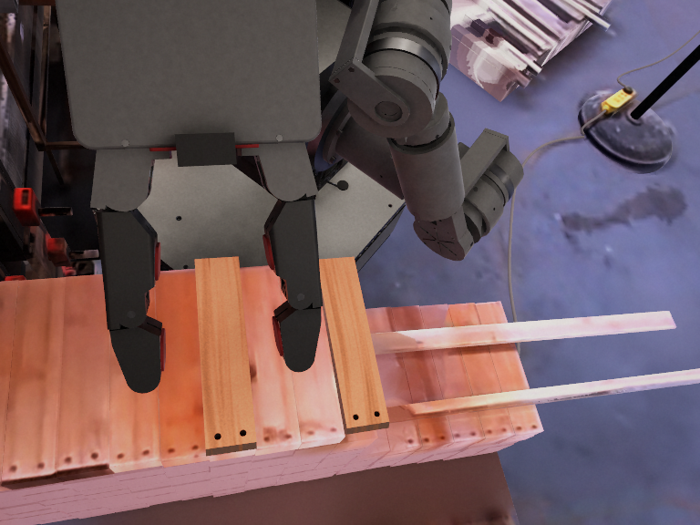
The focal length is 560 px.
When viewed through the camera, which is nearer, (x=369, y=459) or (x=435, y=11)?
(x=435, y=11)

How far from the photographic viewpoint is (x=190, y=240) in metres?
1.20

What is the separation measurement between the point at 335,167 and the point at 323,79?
1.863 feet

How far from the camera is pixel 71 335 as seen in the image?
51.6 centimetres

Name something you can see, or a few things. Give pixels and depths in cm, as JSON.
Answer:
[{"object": "light wooden plank", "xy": [225, 393], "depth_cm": 49.1}, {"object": "wooden strip", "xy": [570, 393], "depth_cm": 73.8}]

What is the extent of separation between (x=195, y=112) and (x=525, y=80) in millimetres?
1903

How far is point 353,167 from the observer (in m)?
1.38

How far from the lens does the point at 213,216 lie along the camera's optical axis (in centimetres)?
124.2

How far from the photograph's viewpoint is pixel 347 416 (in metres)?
0.53

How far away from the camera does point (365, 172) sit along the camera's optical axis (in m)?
0.80

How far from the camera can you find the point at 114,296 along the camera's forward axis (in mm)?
418

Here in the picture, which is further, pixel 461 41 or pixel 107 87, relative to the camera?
pixel 461 41

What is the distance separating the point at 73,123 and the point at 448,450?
601 mm

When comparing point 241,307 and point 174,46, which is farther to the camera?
point 241,307

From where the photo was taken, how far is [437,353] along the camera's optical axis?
73.6cm

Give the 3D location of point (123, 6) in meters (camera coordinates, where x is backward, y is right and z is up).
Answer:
(-0.382, -0.154, 0.173)

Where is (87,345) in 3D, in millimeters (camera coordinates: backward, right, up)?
(-515, -240, -76)

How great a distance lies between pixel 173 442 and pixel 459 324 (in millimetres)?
414
